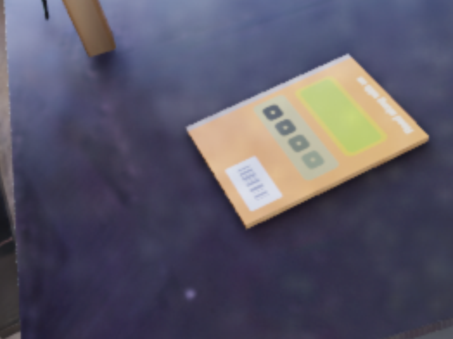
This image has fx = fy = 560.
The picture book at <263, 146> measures 19.4 cm across.
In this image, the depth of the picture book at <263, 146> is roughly 55.4 cm.
